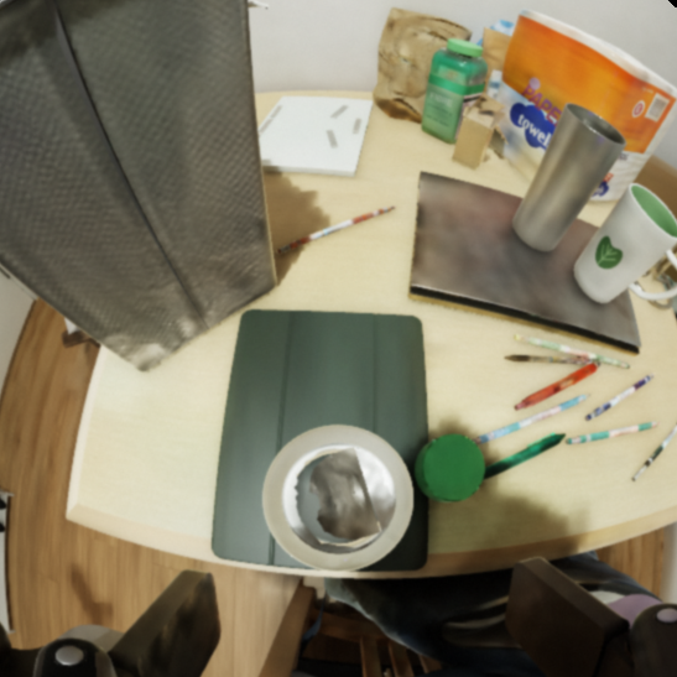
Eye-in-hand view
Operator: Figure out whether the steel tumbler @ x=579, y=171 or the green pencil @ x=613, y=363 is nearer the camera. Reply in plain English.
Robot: the steel tumbler
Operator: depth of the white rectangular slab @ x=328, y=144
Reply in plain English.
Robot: The depth is 0.508 m.
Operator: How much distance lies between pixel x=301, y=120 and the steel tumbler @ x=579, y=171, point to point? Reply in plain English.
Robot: 0.491 m
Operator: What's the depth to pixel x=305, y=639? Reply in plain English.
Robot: Maybe 0.312 m.
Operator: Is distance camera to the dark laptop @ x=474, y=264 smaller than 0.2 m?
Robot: No
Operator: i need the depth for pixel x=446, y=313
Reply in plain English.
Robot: It's about 0.371 m away.
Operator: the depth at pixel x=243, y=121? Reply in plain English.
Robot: Its depth is about 0.189 m.
